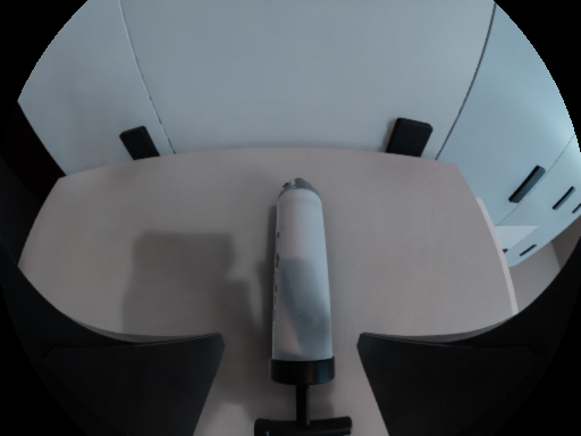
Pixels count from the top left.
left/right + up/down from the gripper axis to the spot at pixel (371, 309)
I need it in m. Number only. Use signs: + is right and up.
(+0.059, -0.012)
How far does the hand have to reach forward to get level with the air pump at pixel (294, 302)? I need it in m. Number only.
0.016
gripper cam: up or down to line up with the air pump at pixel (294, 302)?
up
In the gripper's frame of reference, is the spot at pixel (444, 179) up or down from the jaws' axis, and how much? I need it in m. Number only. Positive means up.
+0.078
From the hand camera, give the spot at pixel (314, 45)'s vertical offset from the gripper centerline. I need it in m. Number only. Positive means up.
+0.204
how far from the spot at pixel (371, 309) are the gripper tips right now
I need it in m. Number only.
0.070
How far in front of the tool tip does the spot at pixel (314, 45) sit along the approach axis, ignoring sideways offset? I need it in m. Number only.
0.113
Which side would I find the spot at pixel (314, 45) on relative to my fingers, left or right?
right
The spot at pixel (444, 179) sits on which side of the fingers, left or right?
right
